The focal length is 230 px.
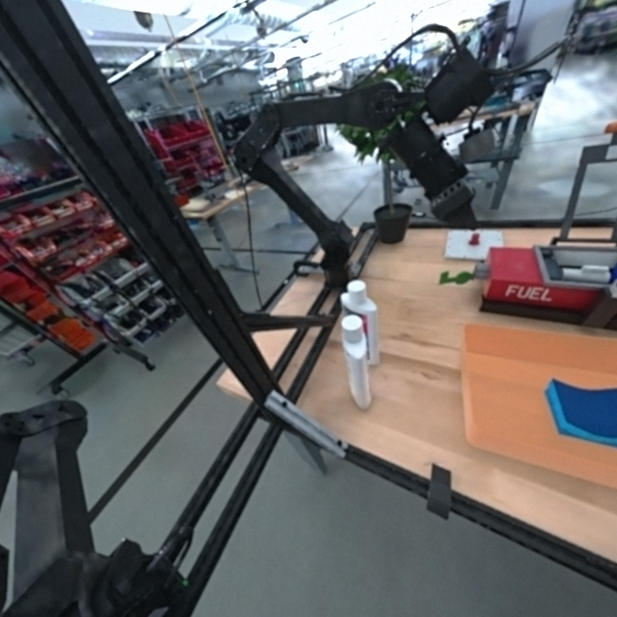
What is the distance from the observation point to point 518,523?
26.4cm

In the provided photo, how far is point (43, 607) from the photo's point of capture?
0.571ft

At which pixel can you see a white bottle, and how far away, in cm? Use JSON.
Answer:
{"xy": [361, 374], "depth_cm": 31.7}

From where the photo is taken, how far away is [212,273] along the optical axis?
215 mm

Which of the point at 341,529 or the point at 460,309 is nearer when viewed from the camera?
the point at 460,309

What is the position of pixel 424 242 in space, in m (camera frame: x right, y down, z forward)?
(0.366, -0.213, 0.719)

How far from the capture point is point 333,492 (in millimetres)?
988

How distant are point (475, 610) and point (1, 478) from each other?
120.2 cm

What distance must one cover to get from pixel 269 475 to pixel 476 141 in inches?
52.88

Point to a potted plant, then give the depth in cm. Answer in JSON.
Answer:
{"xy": [398, 221], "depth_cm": 67.7}

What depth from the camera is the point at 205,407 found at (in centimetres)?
142.0

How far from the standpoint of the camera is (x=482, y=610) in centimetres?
71.2

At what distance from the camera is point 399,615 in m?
0.736

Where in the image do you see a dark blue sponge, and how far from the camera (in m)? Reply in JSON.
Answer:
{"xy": [612, 422], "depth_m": 0.280}

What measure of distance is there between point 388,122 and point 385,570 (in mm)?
1280

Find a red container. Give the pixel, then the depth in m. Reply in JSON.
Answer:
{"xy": [594, 304], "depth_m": 0.377}

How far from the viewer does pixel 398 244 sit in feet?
2.427

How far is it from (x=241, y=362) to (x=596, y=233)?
90.6 centimetres

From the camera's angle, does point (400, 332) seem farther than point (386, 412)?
Yes

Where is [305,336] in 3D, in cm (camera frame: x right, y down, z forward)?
(-0.8, 6.4, 53.7)

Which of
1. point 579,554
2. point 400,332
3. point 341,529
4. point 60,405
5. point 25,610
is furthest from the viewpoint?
point 341,529
